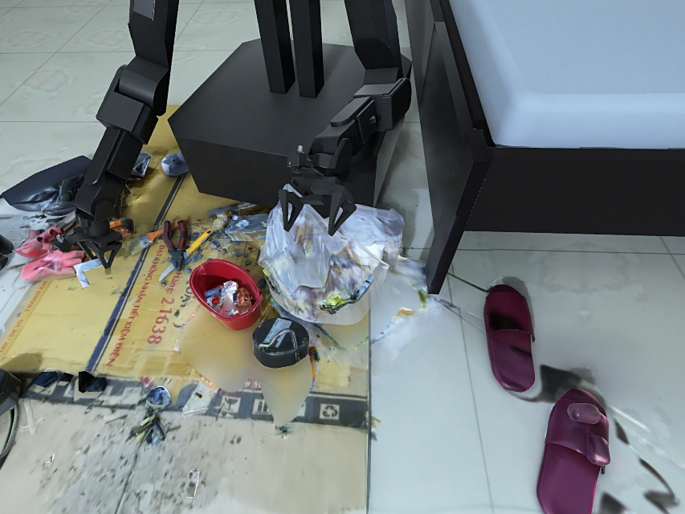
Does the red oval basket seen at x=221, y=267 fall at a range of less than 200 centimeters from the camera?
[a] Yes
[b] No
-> [a]
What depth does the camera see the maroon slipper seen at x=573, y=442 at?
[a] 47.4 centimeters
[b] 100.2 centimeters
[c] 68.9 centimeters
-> [c]
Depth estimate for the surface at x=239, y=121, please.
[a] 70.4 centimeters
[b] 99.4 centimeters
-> [b]
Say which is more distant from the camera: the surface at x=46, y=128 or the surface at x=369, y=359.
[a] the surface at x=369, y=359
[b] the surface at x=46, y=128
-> [b]
